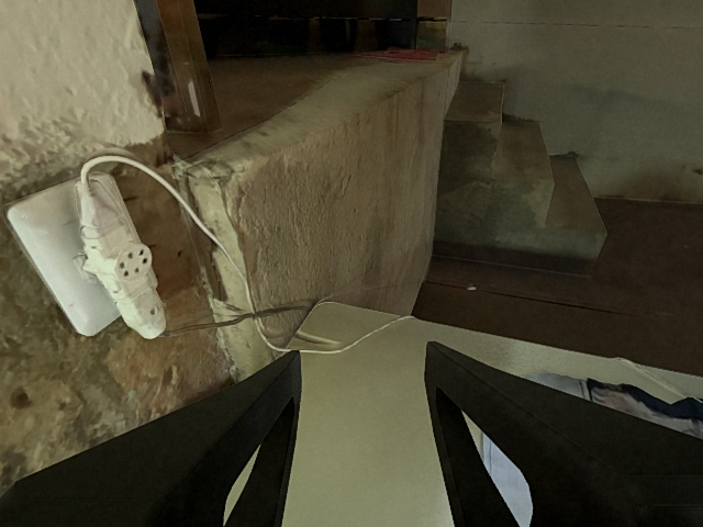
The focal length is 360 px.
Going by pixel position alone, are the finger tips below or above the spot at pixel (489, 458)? Above.
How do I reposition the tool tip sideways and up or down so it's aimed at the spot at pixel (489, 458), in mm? Right 139 mm, then down 246 mm.
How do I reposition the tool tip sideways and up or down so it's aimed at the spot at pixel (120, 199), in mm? Left 198 mm, then up 17 mm.
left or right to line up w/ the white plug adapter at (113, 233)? Left.
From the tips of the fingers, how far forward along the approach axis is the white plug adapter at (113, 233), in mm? 172 mm.
